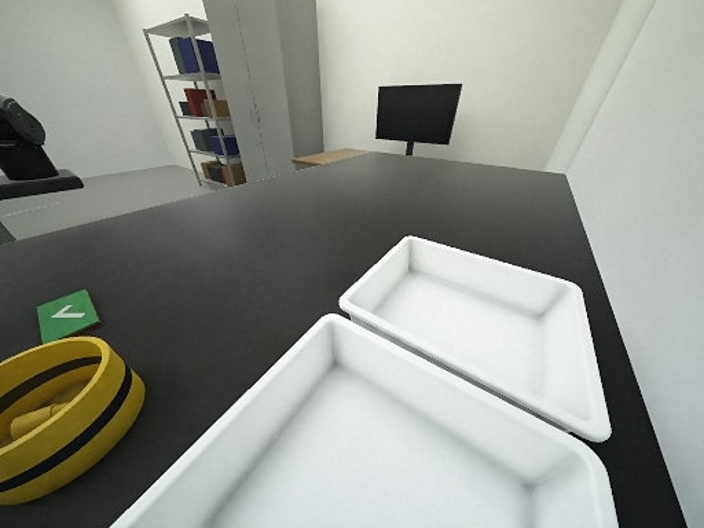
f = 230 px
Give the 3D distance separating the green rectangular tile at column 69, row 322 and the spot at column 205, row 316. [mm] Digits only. 135
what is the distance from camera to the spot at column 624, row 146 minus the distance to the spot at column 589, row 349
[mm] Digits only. 252
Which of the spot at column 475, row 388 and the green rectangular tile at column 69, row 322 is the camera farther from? green rectangular tile at column 69, row 322
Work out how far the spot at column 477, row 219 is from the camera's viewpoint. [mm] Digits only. 490
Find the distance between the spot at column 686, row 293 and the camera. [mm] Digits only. 187
